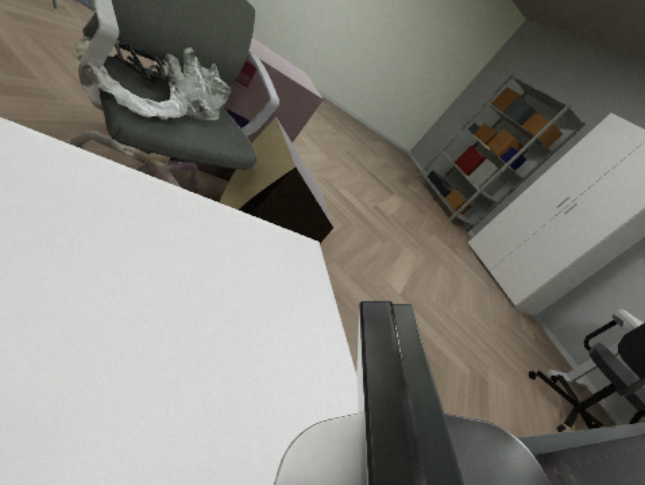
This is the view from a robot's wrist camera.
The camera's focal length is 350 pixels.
[request] Distance from pixel (x=309, y=96) to the crumpled bag at (x=197, y=88)? Measure in mm. Number only.
[reply] 673
[request] Which of these two is further from the camera: pixel (x=255, y=42), the crumpled bag at (x=197, y=88)?
[reply] pixel (x=255, y=42)
[request] Compute the depth of pixel (x=294, y=123) in camera coordinates. Measure in mm. Number only.
[reply] 1751
[request] Okay, pixel (x=3, y=466) versus pixel (x=11, y=181): which one's closer to the camera?
[reply] pixel (x=3, y=466)
[request] What's the camera depth reading for pixel (x=298, y=414)? Measure in mm. Number only.
[reply] 301
[request] Please tell me the depth of pixel (x=309, y=96) as seen from the camera. Measure in mm. Number only.
[reply] 1665
[request] In this picture, how far from the camera is pixel (x=215, y=247)? Measure in mm. Number only.
[reply] 377
